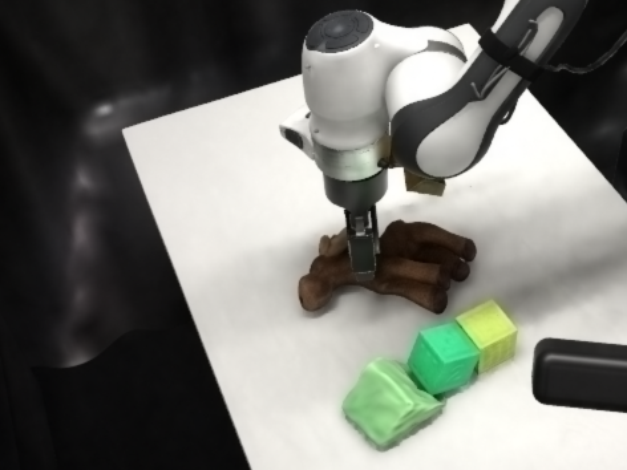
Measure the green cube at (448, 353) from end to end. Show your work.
Real size ≈ 7.5 cm
Edges: (417, 377), (468, 338)
Apparent size = √((468 - 417)² + (377 - 338)²) = 64 px
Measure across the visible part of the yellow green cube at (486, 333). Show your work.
Real size ≈ 7.5 cm
Edges: (474, 308), (502, 362)
Apparent size = √((502 - 474)² + (362 - 308)²) = 61 px
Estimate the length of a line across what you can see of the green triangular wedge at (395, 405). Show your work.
Real size ≈ 8.7 cm
Edges: (362, 370), (415, 426)
Apparent size = √((415 - 362)² + (426 - 370)²) = 77 px
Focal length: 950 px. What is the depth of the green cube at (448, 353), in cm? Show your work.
Distance = focal length × real size / apparent size = 950 × 7.5 / 64 = 111.3 cm
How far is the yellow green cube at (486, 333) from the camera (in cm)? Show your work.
Distance = focal length × real size / apparent size = 950 × 7.5 / 61 = 116.8 cm
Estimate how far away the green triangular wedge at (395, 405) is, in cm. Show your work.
Distance = focal length × real size / apparent size = 950 × 8.7 / 77 = 107.3 cm
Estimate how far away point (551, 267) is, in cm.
125.9
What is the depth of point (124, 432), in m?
1.915
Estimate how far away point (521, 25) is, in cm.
87.8
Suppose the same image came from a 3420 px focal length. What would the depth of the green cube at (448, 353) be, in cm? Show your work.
Distance = focal length × real size / apparent size = 3420 × 7.5 / 64 = 400.8 cm
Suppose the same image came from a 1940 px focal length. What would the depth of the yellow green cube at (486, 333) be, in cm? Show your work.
Distance = focal length × real size / apparent size = 1940 × 7.5 / 61 = 238.5 cm
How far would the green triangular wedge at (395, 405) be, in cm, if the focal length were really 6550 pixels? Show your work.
Distance = focal length × real size / apparent size = 6550 × 8.7 / 77 = 740.1 cm
